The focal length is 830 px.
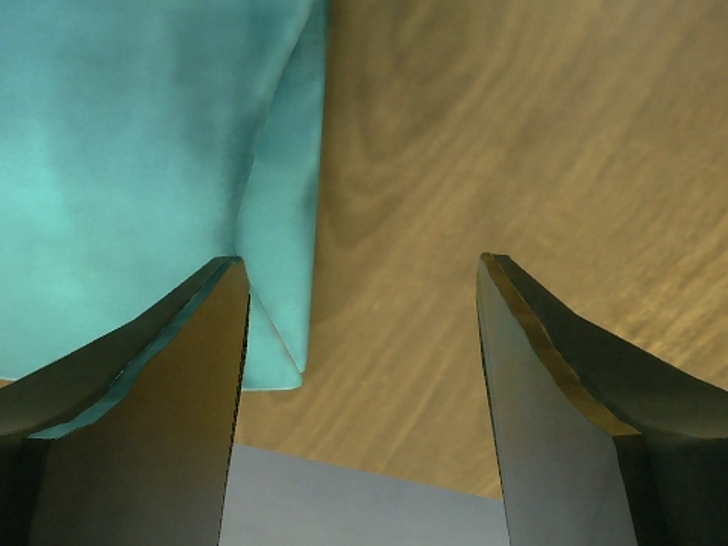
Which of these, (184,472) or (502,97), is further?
(502,97)

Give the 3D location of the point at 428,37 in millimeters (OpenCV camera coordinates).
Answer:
(12, -44, 154)

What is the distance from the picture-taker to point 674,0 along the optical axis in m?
0.145

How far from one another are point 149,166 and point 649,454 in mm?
132

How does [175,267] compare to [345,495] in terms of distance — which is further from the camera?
[345,495]

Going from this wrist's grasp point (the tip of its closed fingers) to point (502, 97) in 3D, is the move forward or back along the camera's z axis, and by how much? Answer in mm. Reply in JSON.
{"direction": "forward", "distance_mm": 19}

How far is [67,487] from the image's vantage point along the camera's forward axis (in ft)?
0.239

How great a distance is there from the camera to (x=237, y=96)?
15.8cm

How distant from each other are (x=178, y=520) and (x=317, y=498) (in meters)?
0.244

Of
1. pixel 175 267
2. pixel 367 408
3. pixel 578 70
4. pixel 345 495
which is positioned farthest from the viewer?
pixel 345 495

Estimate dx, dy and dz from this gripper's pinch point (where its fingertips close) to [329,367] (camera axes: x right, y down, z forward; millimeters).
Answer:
(-9, 33, 100)

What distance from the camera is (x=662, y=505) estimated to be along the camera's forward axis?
0.211ft

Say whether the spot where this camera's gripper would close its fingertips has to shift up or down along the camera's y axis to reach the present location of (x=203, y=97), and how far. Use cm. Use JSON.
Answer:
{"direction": "up", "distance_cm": 2.8}

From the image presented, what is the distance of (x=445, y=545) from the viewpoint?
0.351m

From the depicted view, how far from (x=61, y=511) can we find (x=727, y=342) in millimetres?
193

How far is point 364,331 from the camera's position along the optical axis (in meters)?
0.229

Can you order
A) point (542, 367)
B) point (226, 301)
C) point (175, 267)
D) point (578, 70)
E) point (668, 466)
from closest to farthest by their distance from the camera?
point (668, 466)
point (542, 367)
point (226, 301)
point (578, 70)
point (175, 267)

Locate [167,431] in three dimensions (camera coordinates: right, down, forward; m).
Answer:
(-0.024, 0.020, 0.103)

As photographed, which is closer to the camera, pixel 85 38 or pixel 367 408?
pixel 85 38

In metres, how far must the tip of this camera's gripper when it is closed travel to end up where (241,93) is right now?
0.038

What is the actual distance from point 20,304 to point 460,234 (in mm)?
114

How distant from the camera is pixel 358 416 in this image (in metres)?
0.266

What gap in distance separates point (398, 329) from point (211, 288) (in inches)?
4.24

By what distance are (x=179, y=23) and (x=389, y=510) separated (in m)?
0.255

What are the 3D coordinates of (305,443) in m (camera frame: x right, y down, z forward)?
(-0.020, 0.058, 0.283)

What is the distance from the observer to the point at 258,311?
21.3 cm

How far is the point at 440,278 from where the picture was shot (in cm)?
20.9
